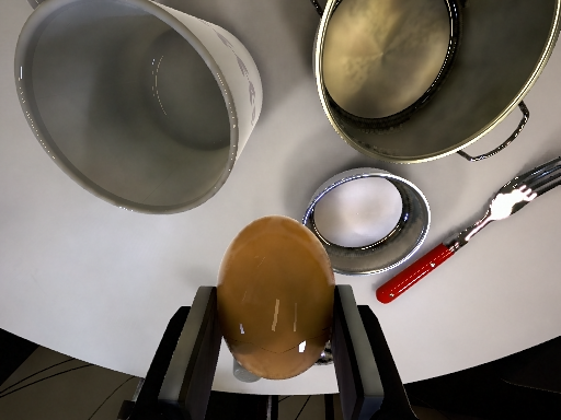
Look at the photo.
1. Vertically, in the tool's frame, how far is it from the tool tip's line to the white mug located at 192,89?
Options: up by 59 millimeters | down by 59 millimeters
up by 59 millimeters
2. What is the separation between the fingertips and the red handled fork located at 511,198?
Options: 323 millimeters | 154 millimeters | 223 millimeters
223 millimeters
3. By how much should the gripper move forward to bring its tips level with the white mug located at 192,89?
Options: 64 millimeters | 33 millimeters | 125 millimeters
125 millimeters
4. remaining end effector advance to the small steel pan located at 385,216?
Options: 812 millimeters | 125 millimeters | 233 millimeters | 435 millimeters
125 millimeters
5. Should the hand be moved left or right to match up with the white mug located at 192,89?
Options: right | left
left
6. From the jaws, how far left or right is the small steel pan located at 385,216?
Options: left by 93 millimeters | right by 93 millimeters
right by 93 millimeters
